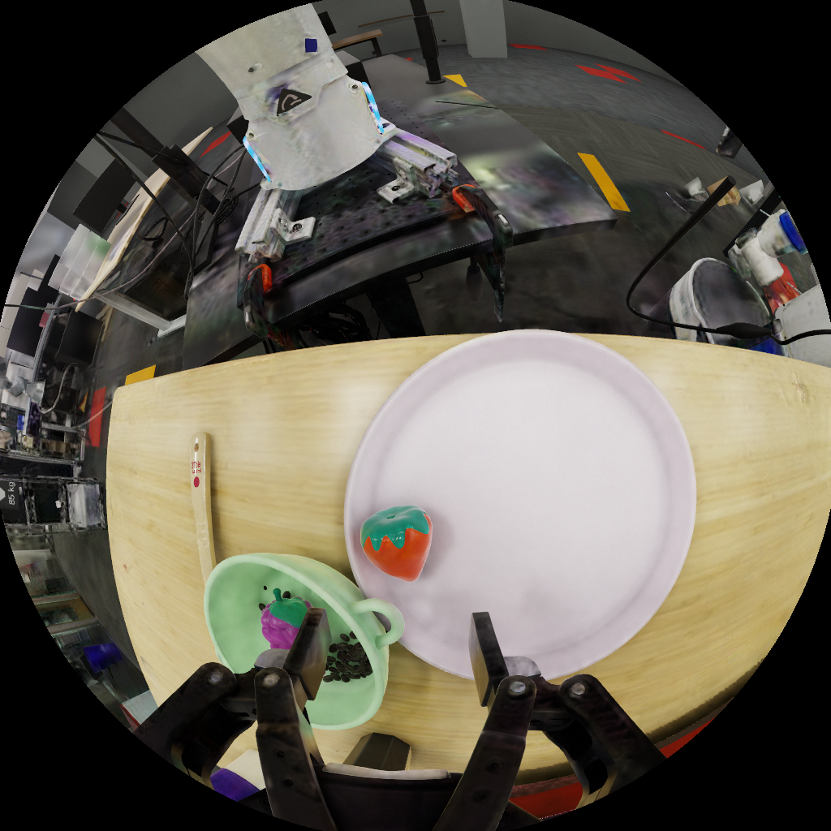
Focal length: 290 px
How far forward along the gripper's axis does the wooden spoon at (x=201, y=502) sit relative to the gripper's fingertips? 112 millimetres
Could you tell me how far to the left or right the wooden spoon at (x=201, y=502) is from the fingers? 195 millimetres to the left
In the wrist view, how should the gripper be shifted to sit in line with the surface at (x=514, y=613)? 76 millimetres to the right / 54 millimetres down
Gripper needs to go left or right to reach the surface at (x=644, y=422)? Right
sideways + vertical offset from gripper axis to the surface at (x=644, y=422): 175 millimetres to the right / 79 millimetres up
